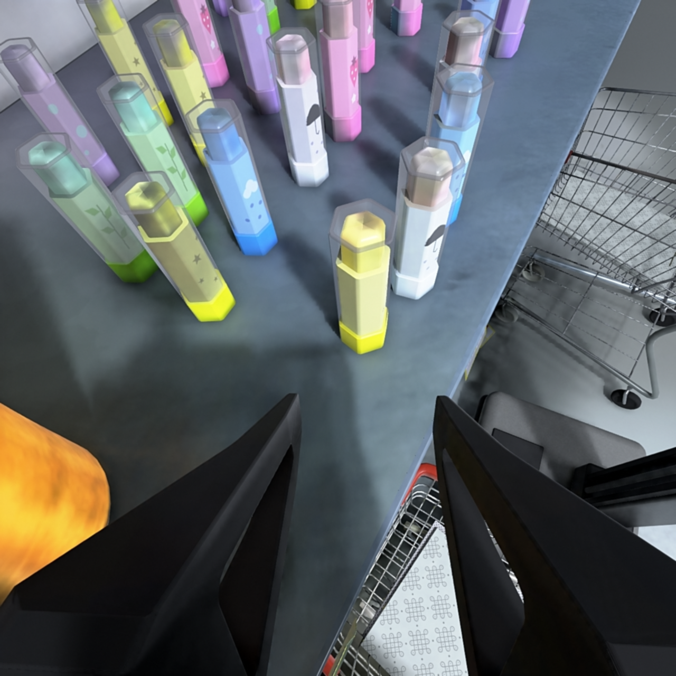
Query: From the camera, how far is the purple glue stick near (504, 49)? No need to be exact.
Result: 0.29 m
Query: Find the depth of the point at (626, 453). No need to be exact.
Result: 1.17 m
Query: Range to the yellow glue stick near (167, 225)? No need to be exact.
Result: 0.14 m
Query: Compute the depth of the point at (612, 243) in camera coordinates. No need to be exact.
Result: 1.14 m
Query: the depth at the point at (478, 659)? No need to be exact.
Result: 0.08 m
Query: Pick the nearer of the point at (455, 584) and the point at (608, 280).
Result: the point at (455, 584)
